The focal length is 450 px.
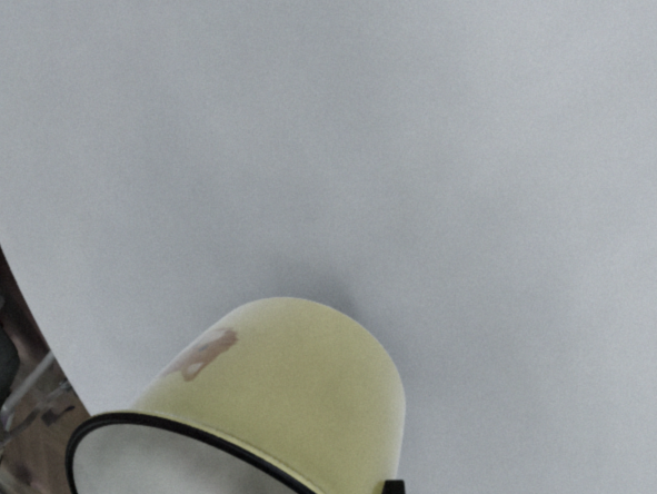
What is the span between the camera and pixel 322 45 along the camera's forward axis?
0.555 feet

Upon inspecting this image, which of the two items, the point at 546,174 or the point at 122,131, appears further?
the point at 122,131

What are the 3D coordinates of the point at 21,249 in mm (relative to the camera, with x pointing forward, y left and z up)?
(235, 189, 5)

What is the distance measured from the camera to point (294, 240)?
0.19 m

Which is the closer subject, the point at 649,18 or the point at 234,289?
the point at 649,18

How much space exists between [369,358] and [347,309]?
2.24 inches

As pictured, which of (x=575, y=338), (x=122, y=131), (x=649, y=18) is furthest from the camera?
(x=122, y=131)

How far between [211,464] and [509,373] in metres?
0.14

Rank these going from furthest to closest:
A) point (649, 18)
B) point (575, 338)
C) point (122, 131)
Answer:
1. point (122, 131)
2. point (575, 338)
3. point (649, 18)

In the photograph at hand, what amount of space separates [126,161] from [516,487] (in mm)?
260

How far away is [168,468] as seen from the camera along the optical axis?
144mm

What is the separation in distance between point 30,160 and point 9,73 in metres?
0.06

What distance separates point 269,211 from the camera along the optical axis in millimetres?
192

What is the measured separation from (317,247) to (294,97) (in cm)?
6.4

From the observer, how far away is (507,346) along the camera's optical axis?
0.597 feet

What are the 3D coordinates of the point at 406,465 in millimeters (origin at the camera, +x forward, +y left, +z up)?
(210, -39, -112)

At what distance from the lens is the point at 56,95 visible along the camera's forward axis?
20.3 centimetres

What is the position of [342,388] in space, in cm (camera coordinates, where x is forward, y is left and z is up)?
(11.7, -0.4, -3.8)

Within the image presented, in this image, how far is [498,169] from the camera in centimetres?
16.6

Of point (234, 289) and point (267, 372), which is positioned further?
point (234, 289)

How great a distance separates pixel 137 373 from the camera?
0.23m

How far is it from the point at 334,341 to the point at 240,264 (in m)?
0.08

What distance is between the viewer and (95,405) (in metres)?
0.25
